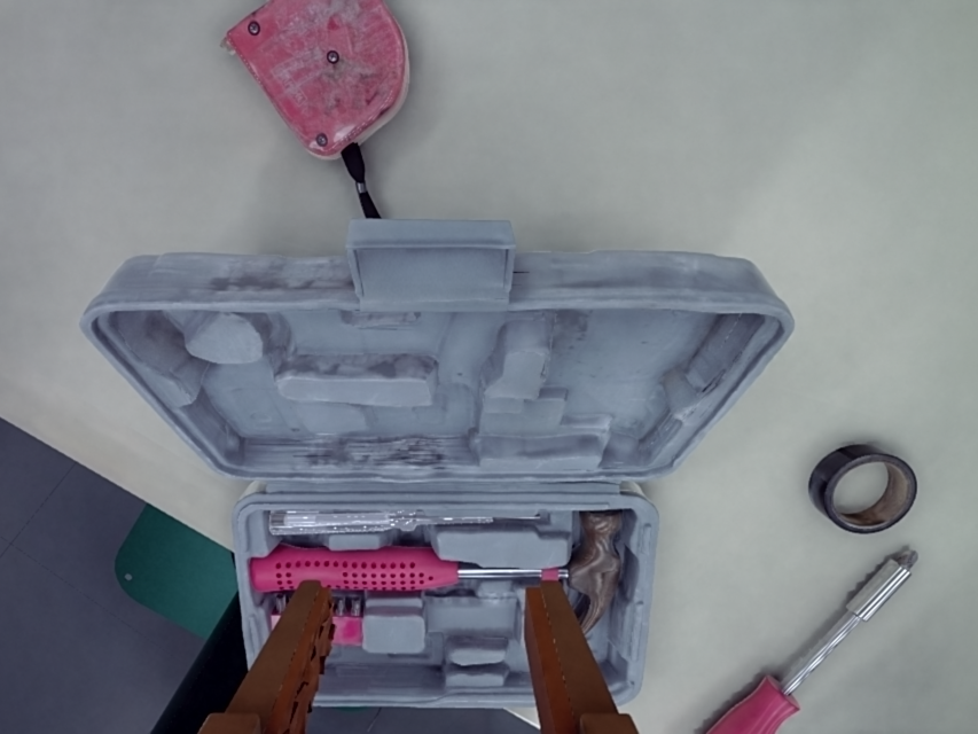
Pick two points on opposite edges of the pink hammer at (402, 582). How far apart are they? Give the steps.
Actual size ≈ 17.5 cm
Edges: (258, 590), (620, 570)
Size in the image = √((620 - 258)² + (590 - 570)²) = 363 px
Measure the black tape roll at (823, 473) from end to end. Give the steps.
Actual size ≈ 4.2 cm
Edges: (842, 528), (881, 449)
Size in the image = √((881 - 842)² + (528 - 449)²) = 88 px
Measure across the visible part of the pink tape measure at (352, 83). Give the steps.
Actual size ≈ 5.5 cm
Edges: (293, 133), (405, 40)
Size in the image = √((405 - 293)² + (133 - 40)²) = 146 px
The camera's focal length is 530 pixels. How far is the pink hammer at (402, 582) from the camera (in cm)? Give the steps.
Distance from the camera = focal length · actual size / size in the image = 530 · 17.5 / 363 = 25.6 cm
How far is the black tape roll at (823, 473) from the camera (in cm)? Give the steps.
Distance from the camera = focal length · actual size / size in the image = 530 · 4.2 / 88 = 25.3 cm
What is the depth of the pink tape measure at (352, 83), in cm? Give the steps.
Distance from the camera = focal length · actual size / size in the image = 530 · 5.5 / 146 = 20.0 cm
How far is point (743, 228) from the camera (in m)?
0.23
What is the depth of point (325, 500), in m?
0.24
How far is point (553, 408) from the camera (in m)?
0.21
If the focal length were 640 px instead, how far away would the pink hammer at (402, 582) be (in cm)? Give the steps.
Distance from the camera = focal length · actual size / size in the image = 640 · 17.5 / 363 = 30.9 cm
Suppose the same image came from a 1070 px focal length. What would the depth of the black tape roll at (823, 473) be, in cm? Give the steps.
Distance from the camera = focal length · actual size / size in the image = 1070 · 4.2 / 88 = 51.1 cm
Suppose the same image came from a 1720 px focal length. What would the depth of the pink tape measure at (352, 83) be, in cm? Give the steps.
Distance from the camera = focal length · actual size / size in the image = 1720 · 5.5 / 146 = 64.8 cm
